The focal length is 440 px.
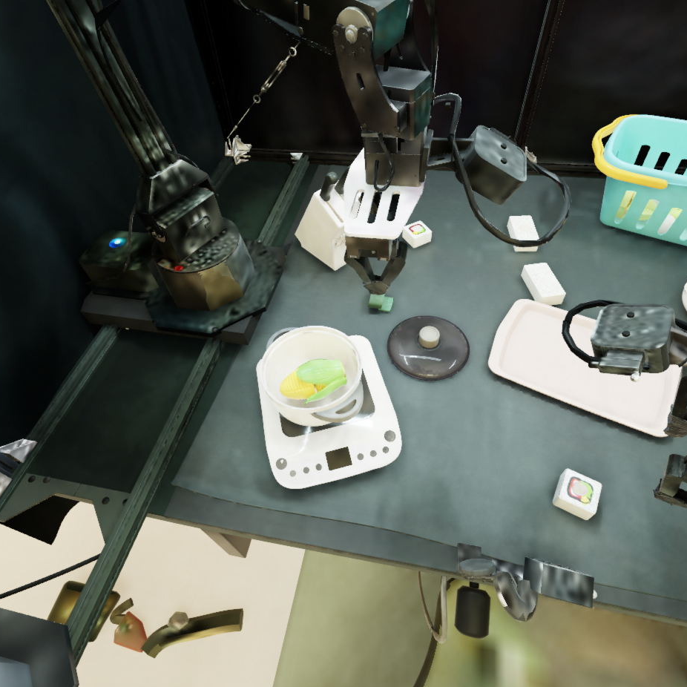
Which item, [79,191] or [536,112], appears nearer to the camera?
[79,191]

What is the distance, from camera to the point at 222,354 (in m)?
0.640

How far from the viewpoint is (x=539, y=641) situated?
58.9 centimetres

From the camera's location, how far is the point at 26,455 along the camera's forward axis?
53.7 centimetres

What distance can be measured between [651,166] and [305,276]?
63.7 centimetres

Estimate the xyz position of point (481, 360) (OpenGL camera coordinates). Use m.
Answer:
(0.190, -0.023, -0.601)

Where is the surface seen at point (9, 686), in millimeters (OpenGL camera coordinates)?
(-273, -280, -367)

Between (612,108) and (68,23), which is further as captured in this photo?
(612,108)

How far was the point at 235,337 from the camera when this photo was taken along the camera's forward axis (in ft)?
2.038

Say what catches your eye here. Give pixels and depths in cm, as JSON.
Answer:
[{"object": "pot lid", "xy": [426, 349], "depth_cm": 60.1}, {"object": "white sushi slice", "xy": [573, 496], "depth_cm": 46.1}, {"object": "toy corn cob", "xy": [319, 370], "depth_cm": 51.2}, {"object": "teal basket", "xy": [673, 131], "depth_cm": 71.9}]

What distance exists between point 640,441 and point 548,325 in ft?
0.615

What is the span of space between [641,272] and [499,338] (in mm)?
281

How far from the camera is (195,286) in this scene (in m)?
0.597

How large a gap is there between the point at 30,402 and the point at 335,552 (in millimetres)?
418

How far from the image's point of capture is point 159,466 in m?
0.518

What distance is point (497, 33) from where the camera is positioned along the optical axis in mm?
712

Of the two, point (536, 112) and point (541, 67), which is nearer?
point (541, 67)

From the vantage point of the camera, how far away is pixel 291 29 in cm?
29.7
